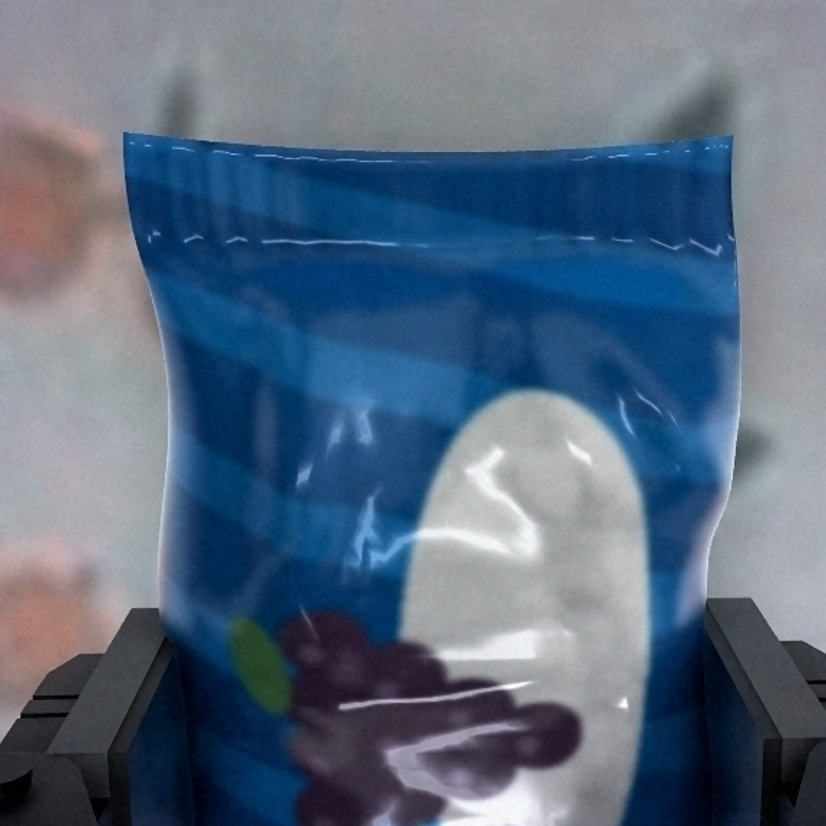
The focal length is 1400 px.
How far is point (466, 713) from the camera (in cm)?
12.7
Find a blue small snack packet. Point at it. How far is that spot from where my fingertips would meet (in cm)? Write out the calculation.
Where the fingertips would meet: at (444, 699), depth ≈ 15.0 cm
Blue small snack packet: at (362, 592), depth ≈ 12.6 cm
Ahead = object depth − fingertip depth = 12.6 − 15.0 = -2.4 cm
Right of the fingertips ≈ -0.7 cm
Down from the fingertips ≈ -1.4 cm
Distance = √(ahead² + right² + down²) = √((-2.4)² + (-0.7)² + (-1.4)²) = 2.9 cm
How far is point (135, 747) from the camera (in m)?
0.117
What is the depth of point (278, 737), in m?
0.131
